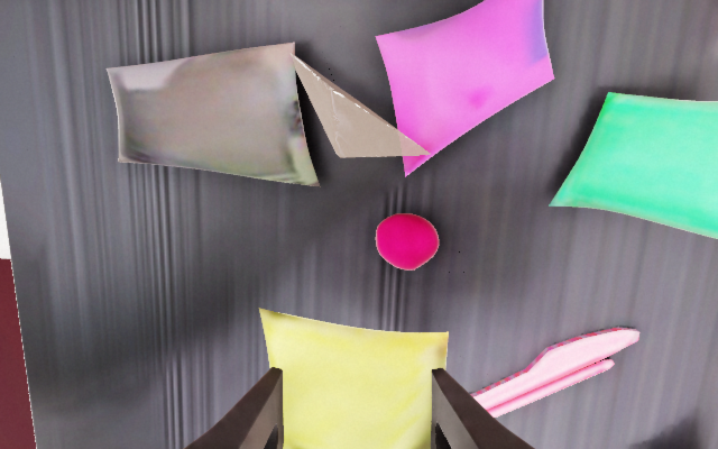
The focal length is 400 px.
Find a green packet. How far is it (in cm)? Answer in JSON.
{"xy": [674, 168], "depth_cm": 13.4}
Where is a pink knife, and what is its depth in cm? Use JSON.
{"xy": [533, 377], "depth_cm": 19.3}
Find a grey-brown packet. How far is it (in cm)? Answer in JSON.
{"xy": [180, 102], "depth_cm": 14.8}
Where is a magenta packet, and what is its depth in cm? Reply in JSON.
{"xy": [444, 79], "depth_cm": 14.8}
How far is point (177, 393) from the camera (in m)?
0.194
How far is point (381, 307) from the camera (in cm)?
18.8
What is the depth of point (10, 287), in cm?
89.3
